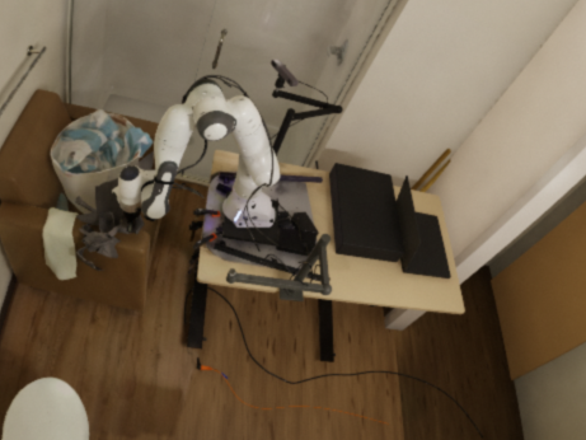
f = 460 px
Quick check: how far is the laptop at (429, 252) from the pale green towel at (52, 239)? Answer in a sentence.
The direct distance between the laptop at (429, 252) and the pale green towel at (52, 239) works out to 1.7 m.
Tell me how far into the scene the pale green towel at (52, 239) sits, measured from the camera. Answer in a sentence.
The pale green towel at (52, 239) lies at roughly 1.8 m from the camera.
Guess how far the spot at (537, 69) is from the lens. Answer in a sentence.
Looking through the camera, the spot at (537, 69) is about 1.9 m away.
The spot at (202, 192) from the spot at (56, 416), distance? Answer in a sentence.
As the crow flies, the spot at (202, 192) to the spot at (56, 416) is 1.8 m.
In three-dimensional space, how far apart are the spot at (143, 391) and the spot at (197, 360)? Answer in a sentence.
In the real scene, the spot at (143, 391) and the spot at (197, 360) are separated by 0.3 m, point to point.
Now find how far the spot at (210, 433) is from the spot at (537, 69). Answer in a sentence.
The spot at (537, 69) and the spot at (210, 433) are 2.4 m apart.
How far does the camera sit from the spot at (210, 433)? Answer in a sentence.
The photo places the spot at (210, 433) at a depth of 2.1 m.
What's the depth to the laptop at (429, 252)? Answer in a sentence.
The z-distance from the camera to the laptop at (429, 252) is 2.1 m.
